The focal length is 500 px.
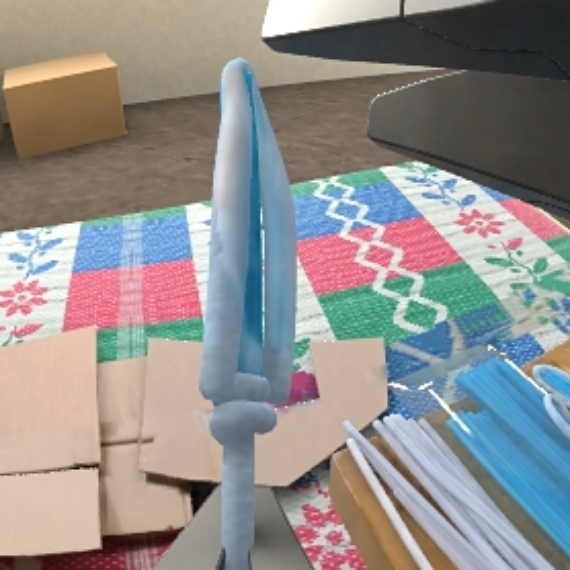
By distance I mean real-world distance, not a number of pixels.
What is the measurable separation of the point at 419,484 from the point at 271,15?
0.328 meters

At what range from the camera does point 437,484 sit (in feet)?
1.044

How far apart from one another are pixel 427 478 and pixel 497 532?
6.2 centimetres

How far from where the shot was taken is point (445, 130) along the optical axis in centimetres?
9.6

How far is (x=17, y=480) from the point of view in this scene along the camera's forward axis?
56.2 centimetres

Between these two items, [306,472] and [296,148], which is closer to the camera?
[306,472]

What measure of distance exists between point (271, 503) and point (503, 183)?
7.4cm

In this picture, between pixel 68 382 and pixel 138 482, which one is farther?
pixel 68 382

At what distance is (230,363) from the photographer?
0.080m

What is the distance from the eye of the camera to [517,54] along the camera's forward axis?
0.043m

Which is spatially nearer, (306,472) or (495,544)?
(495,544)

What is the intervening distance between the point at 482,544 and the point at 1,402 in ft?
2.163

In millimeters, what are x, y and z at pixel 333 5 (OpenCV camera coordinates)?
(7, -38, 60)

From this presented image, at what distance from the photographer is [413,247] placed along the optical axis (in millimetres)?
975

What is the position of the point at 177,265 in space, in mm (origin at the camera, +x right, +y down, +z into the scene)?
(-210, -34, 970)

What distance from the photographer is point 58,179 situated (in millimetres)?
1734

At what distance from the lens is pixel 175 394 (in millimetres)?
697
